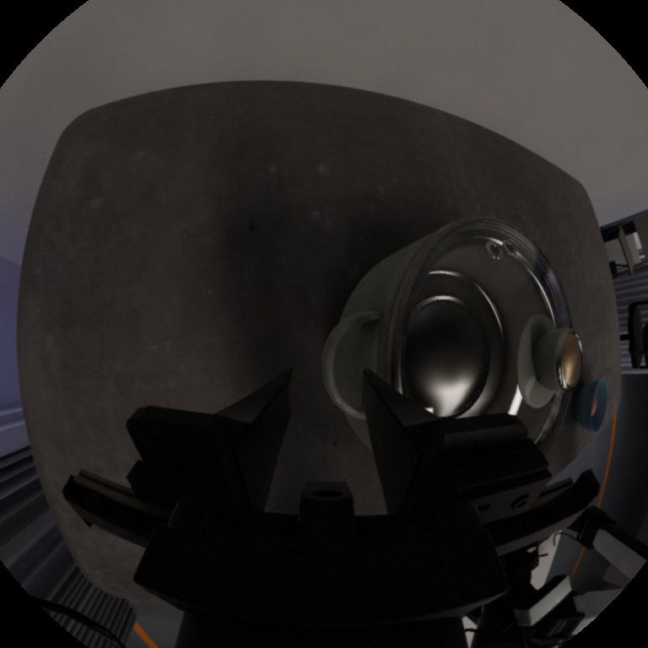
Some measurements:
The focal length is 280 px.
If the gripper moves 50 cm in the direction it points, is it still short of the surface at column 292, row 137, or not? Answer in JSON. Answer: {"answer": false}
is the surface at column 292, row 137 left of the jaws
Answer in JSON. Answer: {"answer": true}
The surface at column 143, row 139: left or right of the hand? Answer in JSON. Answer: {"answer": "left"}
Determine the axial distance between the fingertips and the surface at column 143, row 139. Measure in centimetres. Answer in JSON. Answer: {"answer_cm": 20.6}
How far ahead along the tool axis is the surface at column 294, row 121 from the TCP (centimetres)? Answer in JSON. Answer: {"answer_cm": 27.0}
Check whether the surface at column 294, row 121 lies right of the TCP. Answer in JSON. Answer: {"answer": false}
